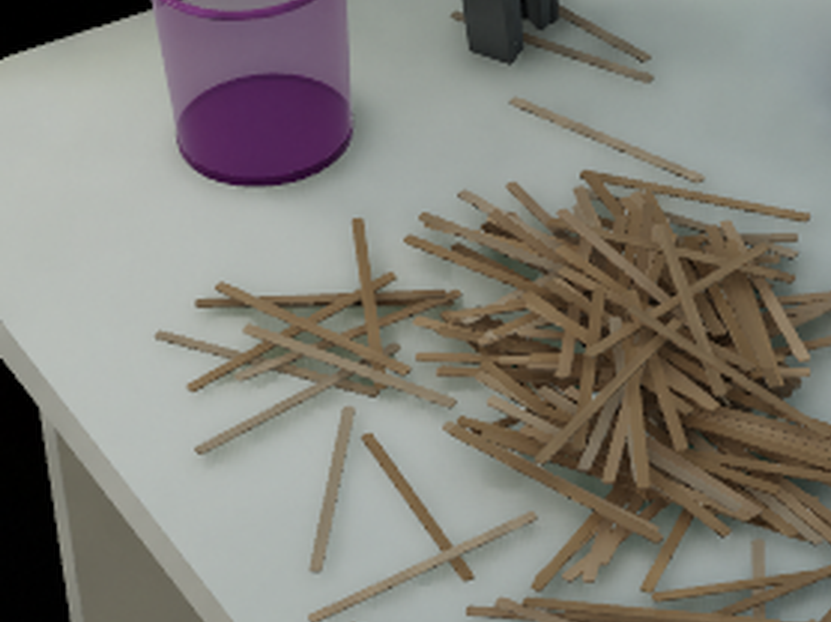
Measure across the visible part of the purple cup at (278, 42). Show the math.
Real span ≈ 8.2 cm
Opposite edges: (162, 45), (349, 41)
Apparent span = √((349 − 162)² + (45 − 41)²) = 187 px
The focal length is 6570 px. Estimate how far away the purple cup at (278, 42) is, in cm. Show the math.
Depth = focal length × real span / apparent span = 6570 × 8.2 / 187 = 288.1 cm
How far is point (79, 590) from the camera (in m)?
3.118
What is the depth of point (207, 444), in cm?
275.5
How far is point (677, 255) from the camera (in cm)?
280.6
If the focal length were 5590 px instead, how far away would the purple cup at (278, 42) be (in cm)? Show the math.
Depth = focal length × real span / apparent span = 5590 × 8.2 / 187 = 245.1 cm
